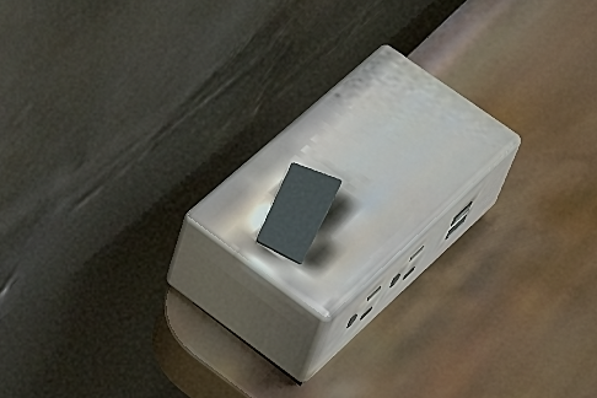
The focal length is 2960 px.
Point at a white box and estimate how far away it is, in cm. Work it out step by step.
Position in the image: (284, 215)
Edges: (275, 137), (411, 281)
Size in the image = √((411 − 275)² + (281 − 137)²) = 198 px
Actual size ≈ 8.0 cm
Distance = focal length × actual size / size in the image = 2960 × 8.0 / 198 = 119.6 cm
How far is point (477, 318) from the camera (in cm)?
120.7
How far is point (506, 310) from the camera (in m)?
1.212
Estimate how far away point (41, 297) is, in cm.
121.2
